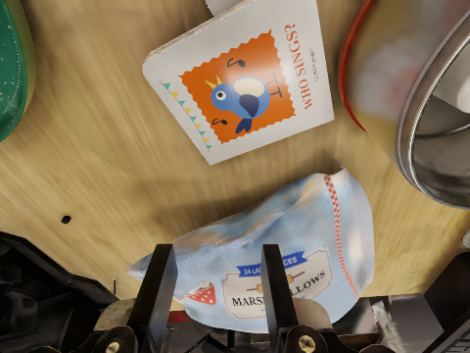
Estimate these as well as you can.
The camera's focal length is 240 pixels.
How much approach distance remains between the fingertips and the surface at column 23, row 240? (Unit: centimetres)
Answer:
Ignoring sideways offset, the surface at column 23, row 240 is ahead of the fingertips along the tool axis by 12.0 centimetres.
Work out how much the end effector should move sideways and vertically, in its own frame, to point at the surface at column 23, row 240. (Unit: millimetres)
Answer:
The sideways and vertical offset from the gripper's axis to the surface at column 23, row 240 is 236 millimetres to the left and 107 millimetres down.
